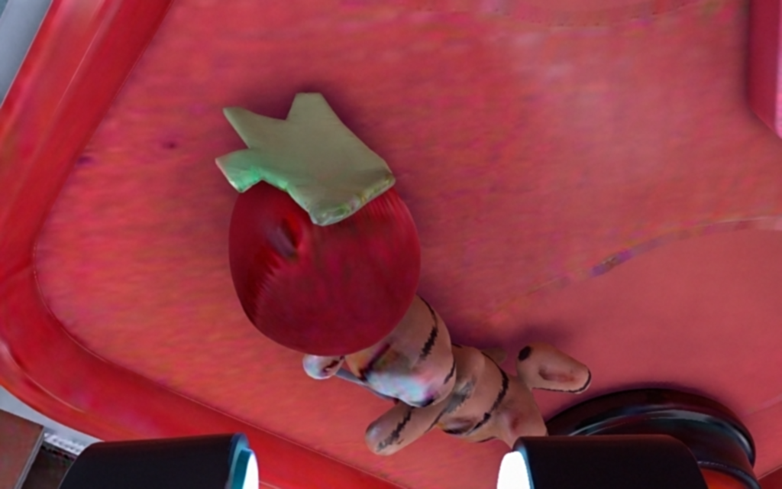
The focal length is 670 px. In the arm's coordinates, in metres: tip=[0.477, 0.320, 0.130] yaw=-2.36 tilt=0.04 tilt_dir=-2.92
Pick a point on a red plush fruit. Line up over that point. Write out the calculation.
Red plush fruit: at (294, 202)
Going straight down, the gripper lands at: (377, 329)
Offset right in the image ≈ -0.015 m
Offset up in the image ≈ 0.030 m
Image right, in the arm's axes = (cos(yaw), sin(yaw)) = (cos(-2.36), sin(-2.36)) = (-0.710, -0.704)
Image up, in the arm's axes = (-sin(yaw), cos(yaw)) = (0.704, -0.710)
Move = offset right × image right + offset up × image up = -0.015 × (-0.710, -0.704) + 0.030 × (0.704, -0.710) = (0.032, -0.011) m
New position = tip + move = (0.477, 0.320) + (0.032, -0.011) = (0.509, 0.309) m
Length of the move = √(0.032² + (-0.011)²) = 0.034 m
Lined up already (within 0.02 m)? 0.034 ≥ 0.02, so no
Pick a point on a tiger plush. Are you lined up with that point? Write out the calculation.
Tiger plush: at (418, 391)
Going straight down, the gripper lands at: (377, 329)
Offset right in the image ≈ 0.011 m
Offset up in the image ≈ -0.032 m
Image right, in the arm's axes = (cos(yaw), sin(yaw)) = (cos(-2.36), sin(-2.36)) = (-0.710, -0.704)
Image up, in the arm's axes = (-sin(yaw), cos(yaw)) = (0.704, -0.710)
Move = offset right × image right + offset up × image up = 0.011 × (-0.710, -0.704) + (-0.032) × (0.704, -0.710) = (-0.030, 0.015) m
New position = tip + move = (0.477, 0.320) + (-0.030, 0.015) = (0.447, 0.335) m
Length of the move = √((-0.030)² + 0.015²) = 0.034 m
Lined up (within 0.02 m)? 0.034 ≥ 0.02, so no
